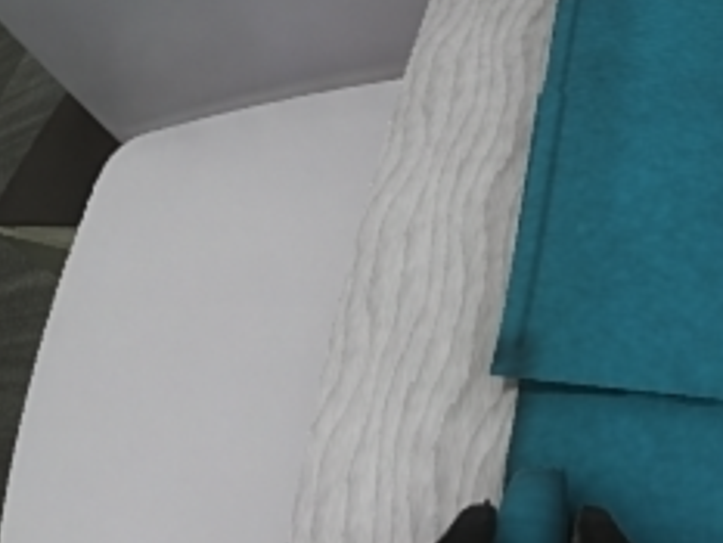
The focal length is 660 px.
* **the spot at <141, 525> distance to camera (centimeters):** 28.8
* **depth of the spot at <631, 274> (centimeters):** 13.1
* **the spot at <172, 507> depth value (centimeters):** 28.6
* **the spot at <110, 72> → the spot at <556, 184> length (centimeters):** 33.9
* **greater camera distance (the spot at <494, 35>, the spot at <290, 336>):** spot at <290, 336>
